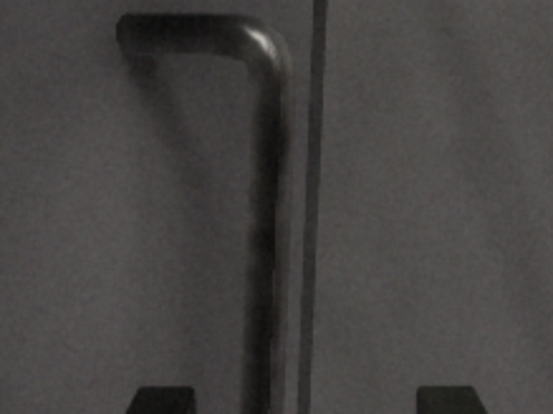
Find the distance between point (132, 92) and the camera.
A. 8.0 inches
B. 4.9 inches
A
Find the distance between point (390, 276) and the camera.
A. 11.4 inches
B. 6.0 inches
A
Find the distance between point (66, 117) and the camera.
A. 26.9 inches
B. 4.0 inches
C. 14.2 inches
D. 7.5 inches
D
